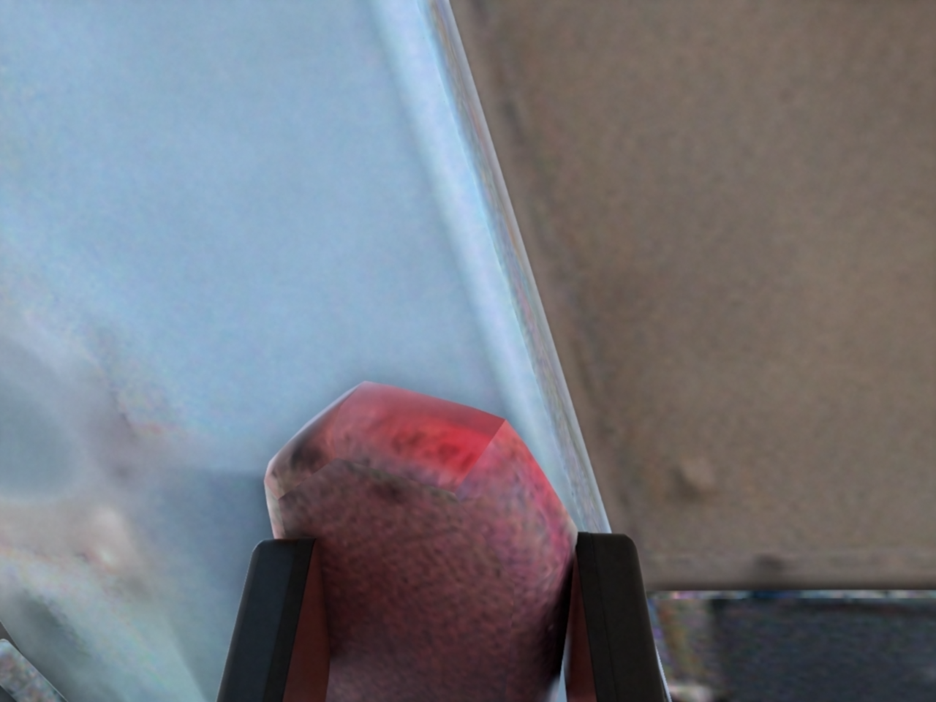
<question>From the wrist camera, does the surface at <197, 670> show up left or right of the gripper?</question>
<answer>Left for the surface at <197, 670>.</answer>
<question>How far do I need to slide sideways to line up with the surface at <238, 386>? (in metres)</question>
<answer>About 0.028 metres to the left, I think.</answer>
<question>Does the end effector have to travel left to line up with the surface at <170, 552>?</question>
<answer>Yes</answer>
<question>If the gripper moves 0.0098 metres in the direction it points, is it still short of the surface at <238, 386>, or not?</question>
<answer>Yes</answer>
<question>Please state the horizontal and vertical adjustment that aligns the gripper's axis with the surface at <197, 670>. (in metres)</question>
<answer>Move the gripper 0.043 metres to the left and 0.046 metres down.</answer>
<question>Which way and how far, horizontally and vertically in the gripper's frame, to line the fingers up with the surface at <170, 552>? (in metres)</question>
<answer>To center the surface at <170, 552> on the tool axis, the gripper moves 0.043 metres to the left and 0.019 metres down.</answer>
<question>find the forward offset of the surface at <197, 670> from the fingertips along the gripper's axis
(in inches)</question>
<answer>1.1 inches more.</answer>
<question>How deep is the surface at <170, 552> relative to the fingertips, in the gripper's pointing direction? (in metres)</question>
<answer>Around 0.028 metres to go.</answer>
